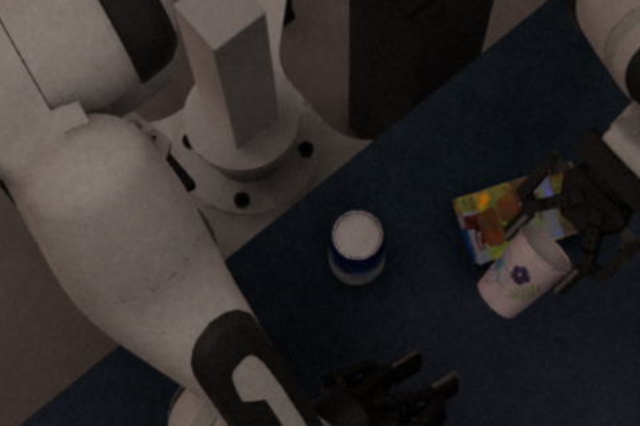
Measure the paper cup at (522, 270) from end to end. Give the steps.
Real span ≈ 10.2 cm
Endpoints: (489, 305), (553, 240)
Span in pixels = √((553 − 489)² + (305 − 240)²) = 91 px
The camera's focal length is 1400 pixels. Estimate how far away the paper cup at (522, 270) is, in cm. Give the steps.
Distance from the camera = focal length × real span / span in pixels = 1400 × 10.2 / 91 = 156.9 cm
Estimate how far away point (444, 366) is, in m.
1.601
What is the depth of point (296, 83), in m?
2.462
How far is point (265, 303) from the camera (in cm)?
160.5
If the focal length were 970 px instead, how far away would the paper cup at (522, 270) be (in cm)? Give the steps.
Distance from the camera = focal length × real span / span in pixels = 970 × 10.2 / 91 = 108.7 cm
